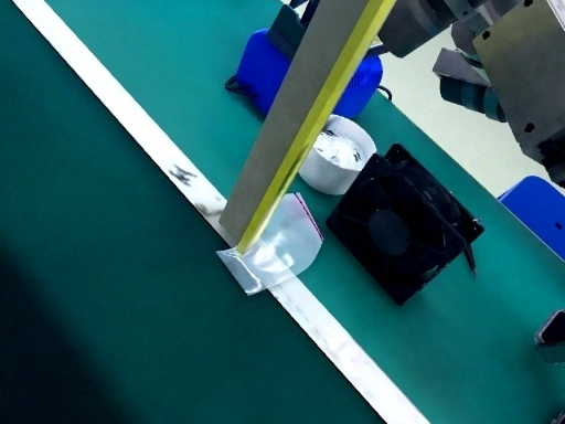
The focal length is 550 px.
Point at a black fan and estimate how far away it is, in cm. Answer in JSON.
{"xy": [397, 205], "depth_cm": 55.6}
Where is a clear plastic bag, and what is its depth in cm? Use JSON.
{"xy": [255, 269], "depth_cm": 53.6}
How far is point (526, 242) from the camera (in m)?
0.732
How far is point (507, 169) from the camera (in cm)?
221.0
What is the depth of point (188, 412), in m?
0.441
